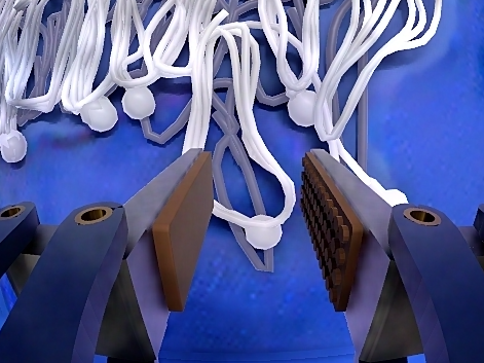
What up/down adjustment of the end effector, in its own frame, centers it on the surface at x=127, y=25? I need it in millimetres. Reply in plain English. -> The up/down offset of the surface at x=127, y=25 from the tool axis, in the gripper's own frame, is 64 millimetres up.
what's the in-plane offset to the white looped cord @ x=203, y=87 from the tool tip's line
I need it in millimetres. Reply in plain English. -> Adjust 22 millimetres to the left and 30 millimetres up.
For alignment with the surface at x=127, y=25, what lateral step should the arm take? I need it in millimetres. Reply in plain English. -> Maybe 60 millimetres to the left.
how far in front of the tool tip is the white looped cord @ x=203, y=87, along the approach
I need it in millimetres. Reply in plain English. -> Still 35 millimetres.
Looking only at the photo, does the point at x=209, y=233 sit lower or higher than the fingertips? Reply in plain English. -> In the photo, the point at x=209, y=233 appears lower than the fingertips.
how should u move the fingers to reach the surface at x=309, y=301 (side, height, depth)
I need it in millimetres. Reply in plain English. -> 27 millimetres to the right, 72 millimetres down and 19 millimetres forward, gripper frame.
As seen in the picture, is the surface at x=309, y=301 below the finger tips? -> Yes.
